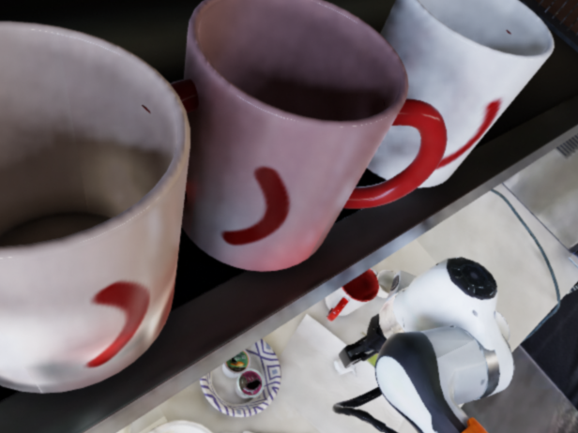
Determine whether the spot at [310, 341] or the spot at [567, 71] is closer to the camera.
The spot at [567, 71]
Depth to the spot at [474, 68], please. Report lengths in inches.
Approx. 8.1 inches
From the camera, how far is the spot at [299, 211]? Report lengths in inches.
Approx. 6.7 inches
